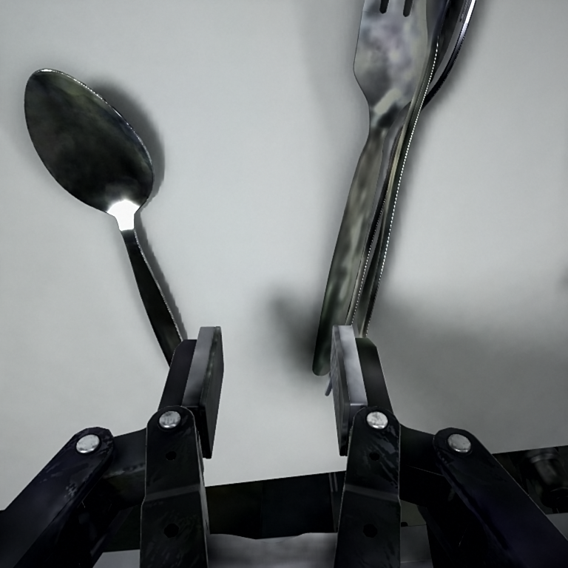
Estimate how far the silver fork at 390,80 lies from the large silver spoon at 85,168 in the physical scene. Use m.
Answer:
0.116 m
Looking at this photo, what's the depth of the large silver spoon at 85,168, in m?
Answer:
0.174 m
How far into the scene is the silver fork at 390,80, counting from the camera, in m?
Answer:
0.148 m
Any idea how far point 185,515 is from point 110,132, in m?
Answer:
0.131 m
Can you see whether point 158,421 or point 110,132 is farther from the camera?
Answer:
point 110,132
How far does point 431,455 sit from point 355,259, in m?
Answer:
0.098 m
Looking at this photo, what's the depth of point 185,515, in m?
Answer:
0.089 m
